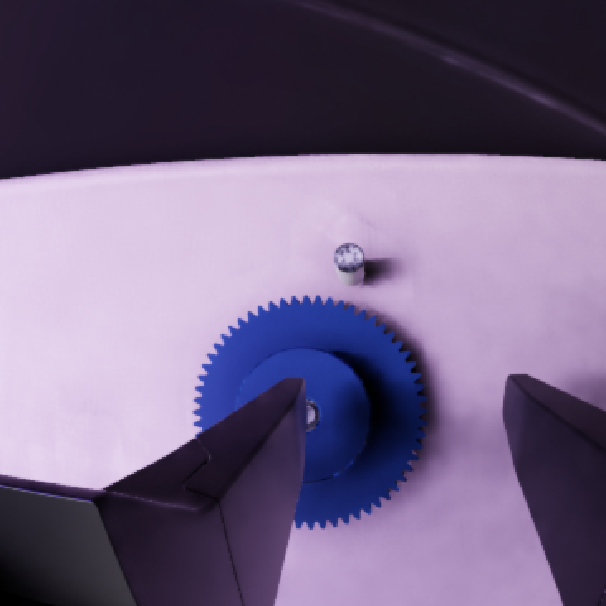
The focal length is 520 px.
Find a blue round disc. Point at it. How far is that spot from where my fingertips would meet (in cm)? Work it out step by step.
Where the fingertips would meet: pixel (406, 400), depth ≈ 10.8 cm
Blue round disc: pixel (348, 389), depth ≈ 12.3 cm
Forward = object depth - fingertip depth = 12.3 - 10.8 = 1.5 cm
Right of the fingertips ≈ -1.3 cm
Down from the fingertips ≈ 0.1 cm
Straight-line distance = √(forward² + right² + down²) = √(1.5² + (-1.3)² + 0.1²) = 2.0 cm
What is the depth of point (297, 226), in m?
0.153
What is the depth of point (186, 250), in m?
0.151
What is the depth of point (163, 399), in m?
0.142
